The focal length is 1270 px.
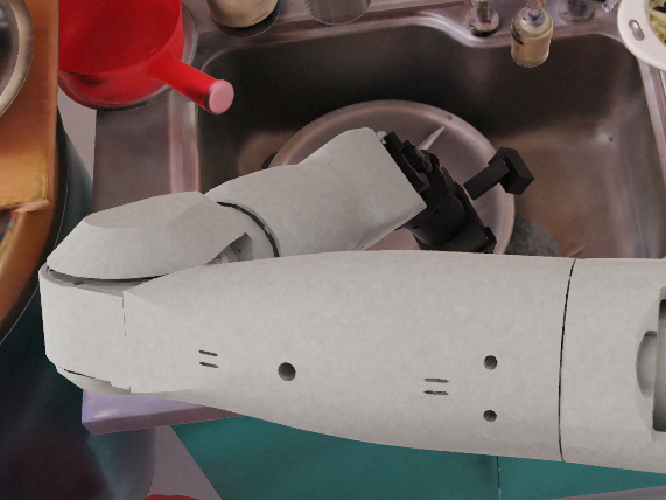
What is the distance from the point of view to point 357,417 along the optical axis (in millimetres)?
696

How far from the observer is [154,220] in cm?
80.3

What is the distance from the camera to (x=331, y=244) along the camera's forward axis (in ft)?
3.188

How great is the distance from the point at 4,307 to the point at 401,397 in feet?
2.473

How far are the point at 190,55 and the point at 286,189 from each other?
2.174 feet

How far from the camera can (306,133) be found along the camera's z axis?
167.1 centimetres

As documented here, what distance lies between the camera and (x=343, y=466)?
1723 millimetres

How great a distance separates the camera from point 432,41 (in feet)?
5.312

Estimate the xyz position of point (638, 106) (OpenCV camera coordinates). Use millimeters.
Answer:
(378, -177, 1548)

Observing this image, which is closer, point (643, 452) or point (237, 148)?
point (643, 452)

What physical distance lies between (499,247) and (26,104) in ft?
1.907

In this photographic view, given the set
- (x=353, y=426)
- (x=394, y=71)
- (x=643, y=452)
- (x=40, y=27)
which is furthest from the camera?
(x=394, y=71)

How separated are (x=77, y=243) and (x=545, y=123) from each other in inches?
40.26

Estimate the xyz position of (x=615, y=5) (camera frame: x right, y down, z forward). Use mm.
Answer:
(335, -290, 1487)

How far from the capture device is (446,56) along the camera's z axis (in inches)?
64.02

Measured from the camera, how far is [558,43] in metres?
1.567

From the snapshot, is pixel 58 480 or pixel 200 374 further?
pixel 58 480
